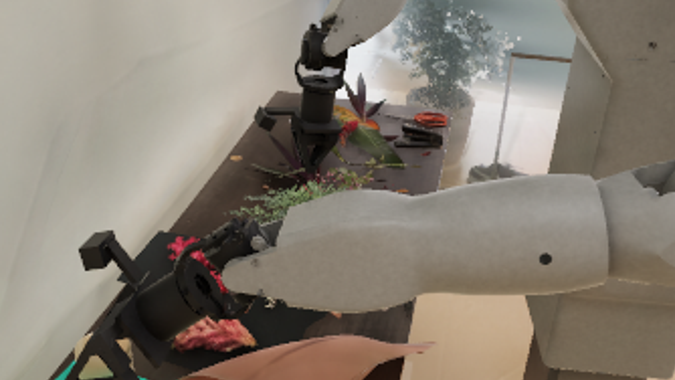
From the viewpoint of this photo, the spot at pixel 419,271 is 26.6 in away.
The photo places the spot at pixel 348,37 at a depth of 47.4 in.
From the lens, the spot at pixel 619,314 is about 38.0 in away.
